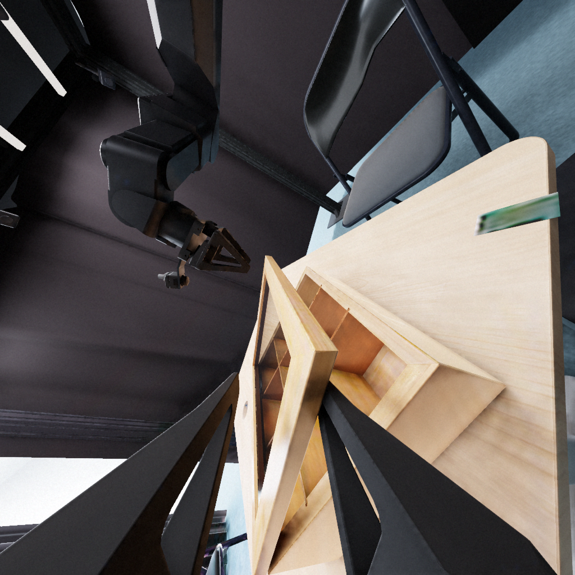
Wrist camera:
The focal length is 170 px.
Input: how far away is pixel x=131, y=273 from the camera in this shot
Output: About 1291 millimeters
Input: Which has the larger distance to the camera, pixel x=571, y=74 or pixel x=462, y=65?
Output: Pixel x=462, y=65
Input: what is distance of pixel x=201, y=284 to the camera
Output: About 1462 millimeters
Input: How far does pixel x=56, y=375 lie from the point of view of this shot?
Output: About 1149 millimeters
